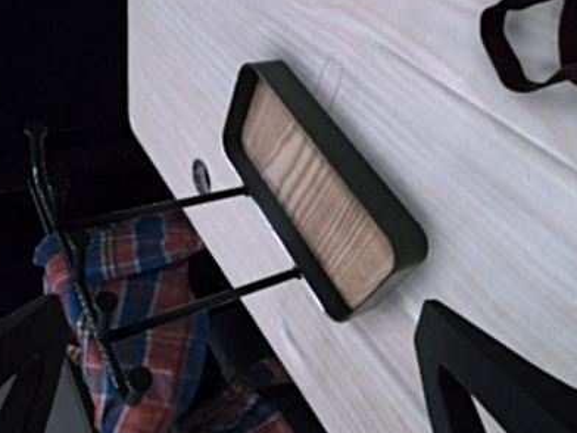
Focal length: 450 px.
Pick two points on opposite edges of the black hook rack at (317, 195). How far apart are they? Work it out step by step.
Physical size ≈ 20.6 cm
Opposite edges: (67, 270), (360, 153)
Size in pixels = √((360 - 67)² + (270 - 153)²) = 315 px
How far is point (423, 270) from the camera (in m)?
0.290
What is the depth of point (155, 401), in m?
1.012
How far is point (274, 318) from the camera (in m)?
0.481
